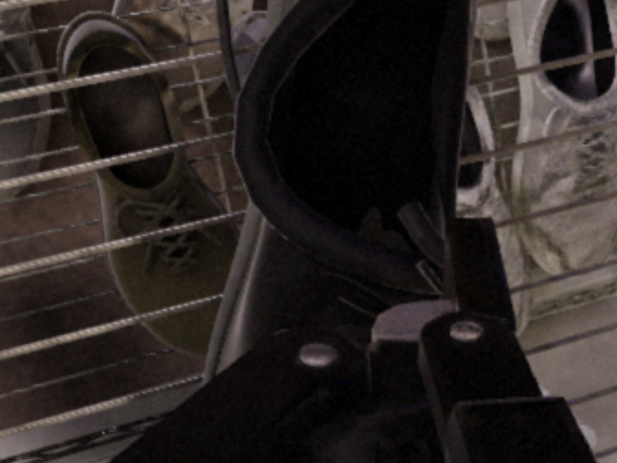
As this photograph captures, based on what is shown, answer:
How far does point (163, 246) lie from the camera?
74.0 centimetres

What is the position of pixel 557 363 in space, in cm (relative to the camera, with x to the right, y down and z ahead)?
(22.1, 11.7, 88.7)

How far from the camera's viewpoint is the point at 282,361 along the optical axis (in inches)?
4.67

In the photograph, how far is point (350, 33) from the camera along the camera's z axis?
1.114 ft

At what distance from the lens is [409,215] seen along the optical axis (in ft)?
0.951

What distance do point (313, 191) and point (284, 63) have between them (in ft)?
0.206

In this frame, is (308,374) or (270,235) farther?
(270,235)

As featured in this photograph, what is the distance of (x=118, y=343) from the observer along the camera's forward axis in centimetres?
99.4

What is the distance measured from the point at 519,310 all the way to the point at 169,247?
0.304 metres

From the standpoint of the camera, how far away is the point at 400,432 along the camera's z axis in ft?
0.390

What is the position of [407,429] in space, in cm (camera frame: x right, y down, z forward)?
(1.2, 2.3, 11.9)

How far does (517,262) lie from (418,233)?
1.863 ft

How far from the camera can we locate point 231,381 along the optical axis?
4.52 inches

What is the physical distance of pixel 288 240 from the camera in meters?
0.303

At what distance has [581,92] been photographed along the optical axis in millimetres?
847

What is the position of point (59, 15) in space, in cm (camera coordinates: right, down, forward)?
(-21.6, -18.9, 90.8)

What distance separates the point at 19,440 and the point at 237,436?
3.002ft

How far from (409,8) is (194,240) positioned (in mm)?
434

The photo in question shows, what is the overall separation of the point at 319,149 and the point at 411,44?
48 millimetres

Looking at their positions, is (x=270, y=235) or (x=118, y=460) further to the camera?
(x=270, y=235)
